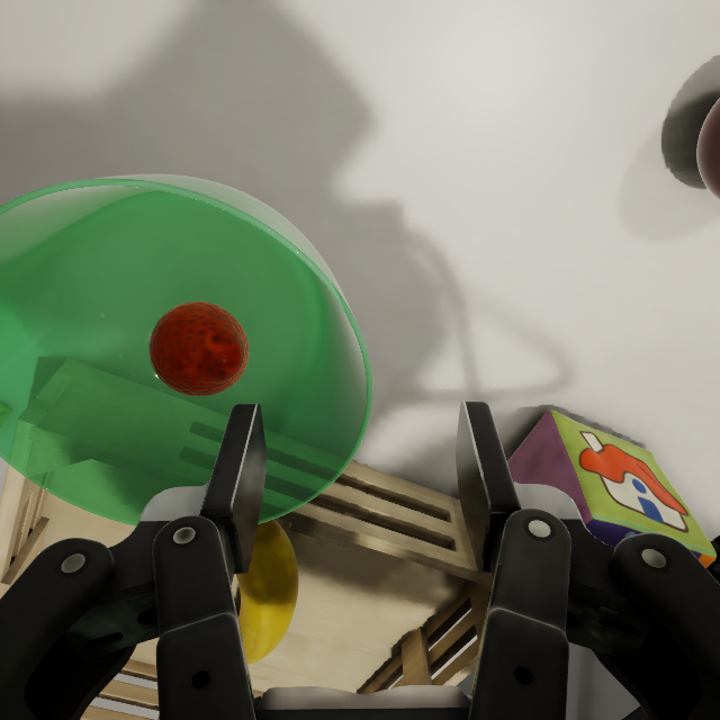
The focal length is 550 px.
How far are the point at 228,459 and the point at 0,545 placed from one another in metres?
0.247

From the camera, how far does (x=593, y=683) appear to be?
1.431 m

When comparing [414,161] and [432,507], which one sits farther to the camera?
[432,507]

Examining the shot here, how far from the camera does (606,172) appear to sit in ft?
0.782

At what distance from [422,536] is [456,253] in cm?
16.2

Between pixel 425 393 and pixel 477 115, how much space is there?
142 mm

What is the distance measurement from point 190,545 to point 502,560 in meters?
0.055

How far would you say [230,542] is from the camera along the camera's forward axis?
11.4 centimetres

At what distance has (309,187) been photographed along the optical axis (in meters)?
0.242

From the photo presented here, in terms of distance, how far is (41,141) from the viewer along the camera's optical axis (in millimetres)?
231

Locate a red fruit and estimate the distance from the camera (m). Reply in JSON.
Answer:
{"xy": [215, 356], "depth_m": 0.227}

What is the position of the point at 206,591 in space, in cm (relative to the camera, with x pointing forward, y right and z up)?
(9.1, -2.5, -3.8)

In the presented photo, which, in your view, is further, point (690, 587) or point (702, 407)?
point (702, 407)

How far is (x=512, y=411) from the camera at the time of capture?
1.018 ft

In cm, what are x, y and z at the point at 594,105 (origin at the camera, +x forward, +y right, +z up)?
(22.4, 9.5, 10.4)

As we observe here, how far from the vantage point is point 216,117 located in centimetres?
22.6

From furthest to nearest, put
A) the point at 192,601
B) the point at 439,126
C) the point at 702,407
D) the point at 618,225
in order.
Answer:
1. the point at 702,407
2. the point at 618,225
3. the point at 439,126
4. the point at 192,601

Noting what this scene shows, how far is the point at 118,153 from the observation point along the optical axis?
0.768 ft
